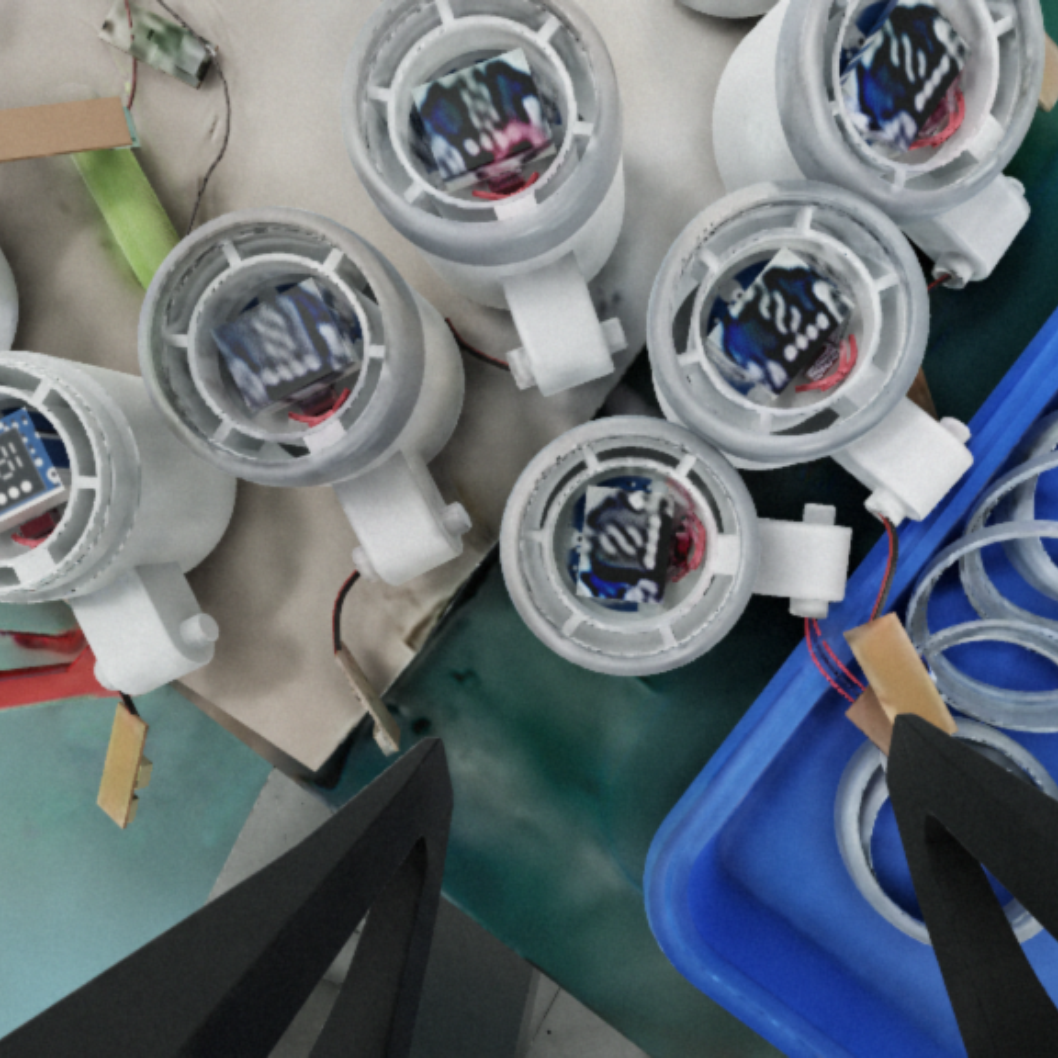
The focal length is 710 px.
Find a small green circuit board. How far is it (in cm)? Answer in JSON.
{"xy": [162, 45], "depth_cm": 19.7}
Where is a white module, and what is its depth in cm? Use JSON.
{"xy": [26, 496], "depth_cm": 15.7}
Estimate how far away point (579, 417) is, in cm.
20.0
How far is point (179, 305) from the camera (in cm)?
15.4
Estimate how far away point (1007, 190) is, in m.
0.18
